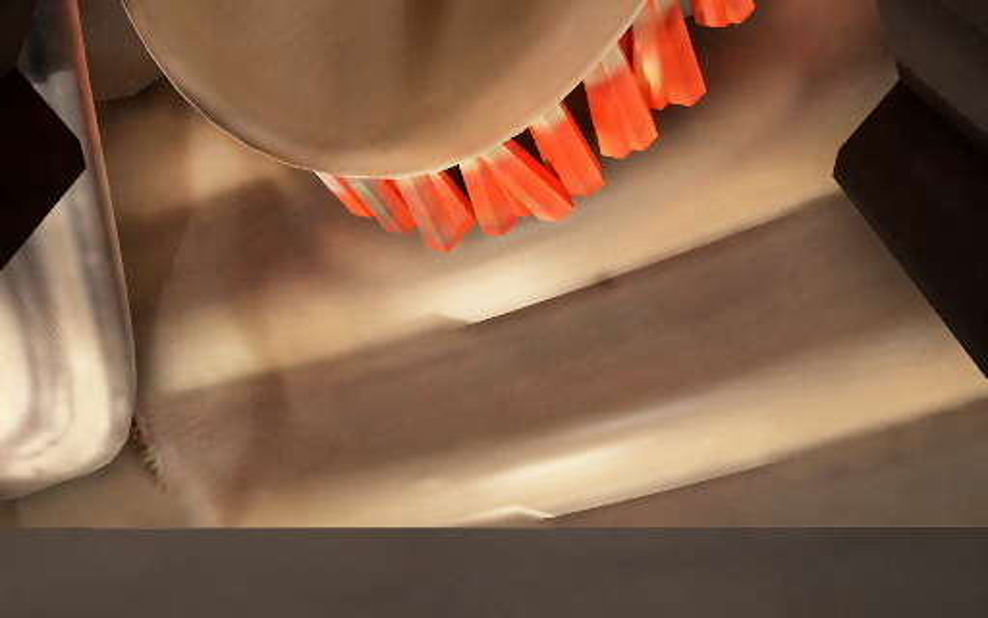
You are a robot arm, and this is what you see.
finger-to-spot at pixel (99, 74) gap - 57 mm
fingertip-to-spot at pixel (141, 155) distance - 57 mm
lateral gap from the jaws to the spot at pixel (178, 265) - left 42 mm
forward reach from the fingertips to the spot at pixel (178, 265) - 11 mm
